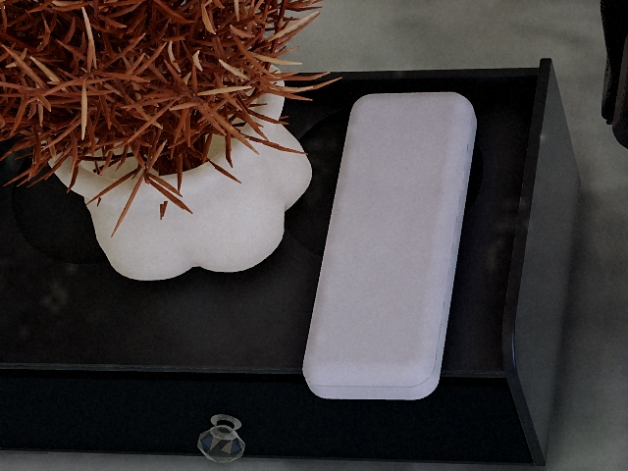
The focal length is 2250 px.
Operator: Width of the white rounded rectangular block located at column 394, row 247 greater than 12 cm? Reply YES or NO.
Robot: NO
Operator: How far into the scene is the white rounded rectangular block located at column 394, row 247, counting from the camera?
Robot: approx. 84.3 cm
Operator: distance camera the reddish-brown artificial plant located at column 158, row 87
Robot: approx. 77.5 cm
